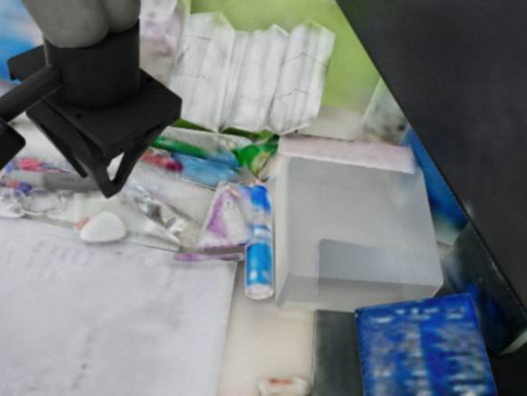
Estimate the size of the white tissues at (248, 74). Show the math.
Physical span ≈ 14.1 cm
Endpoints: (173, 69), (325, 81)
Apparent span = √((325 − 173)² + (81 − 69)²) = 152 px
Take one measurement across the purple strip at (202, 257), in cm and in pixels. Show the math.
Physical span ≈ 6.1 cm
Endpoints: (173, 257), (244, 257)
Apparent span = 244 − 173 = 71 px
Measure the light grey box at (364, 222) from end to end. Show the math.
Physical span ≈ 13.5 cm
Endpoints: (275, 222), (432, 222)
Apparent span = 432 − 275 = 157 px
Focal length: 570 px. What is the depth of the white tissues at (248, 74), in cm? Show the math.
Depth = focal length × physical span ÷ apparent span = 570 × 14.1 ÷ 152 = 52.9 cm
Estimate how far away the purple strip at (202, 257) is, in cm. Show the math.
Depth = focal length × physical span ÷ apparent span = 570 × 6.1 ÷ 71 = 49.0 cm
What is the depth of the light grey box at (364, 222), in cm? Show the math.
Depth = focal length × physical span ÷ apparent span = 570 × 13.5 ÷ 157 = 49.0 cm
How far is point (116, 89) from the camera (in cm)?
35.0
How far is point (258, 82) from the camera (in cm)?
54.0
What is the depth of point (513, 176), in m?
0.329
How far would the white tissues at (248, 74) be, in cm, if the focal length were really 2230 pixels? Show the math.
Depth = focal length × physical span ÷ apparent span = 2230 × 14.1 ÷ 152 = 206.9 cm
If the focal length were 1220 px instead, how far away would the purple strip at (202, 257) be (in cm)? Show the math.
Depth = focal length × physical span ÷ apparent span = 1220 × 6.1 ÷ 71 = 104.8 cm
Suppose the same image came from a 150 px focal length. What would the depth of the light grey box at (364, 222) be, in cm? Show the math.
Depth = focal length × physical span ÷ apparent span = 150 × 13.5 ÷ 157 = 12.9 cm
